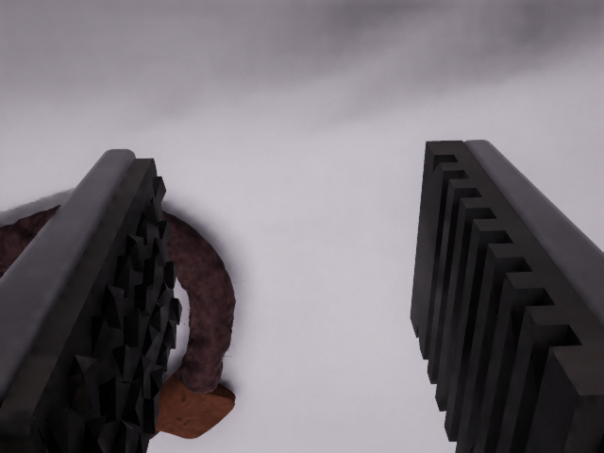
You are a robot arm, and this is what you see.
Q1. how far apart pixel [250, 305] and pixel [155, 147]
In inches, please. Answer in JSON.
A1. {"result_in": 1.5}

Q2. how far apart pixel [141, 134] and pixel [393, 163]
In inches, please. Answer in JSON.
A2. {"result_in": 2.0}

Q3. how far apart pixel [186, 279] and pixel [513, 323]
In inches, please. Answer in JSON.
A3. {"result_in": 3.3}

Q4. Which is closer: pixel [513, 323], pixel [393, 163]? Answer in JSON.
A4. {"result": "pixel [513, 323]"}

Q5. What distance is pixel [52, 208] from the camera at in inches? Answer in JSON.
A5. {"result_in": 4.8}

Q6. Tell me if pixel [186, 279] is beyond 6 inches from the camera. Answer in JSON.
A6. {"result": false}

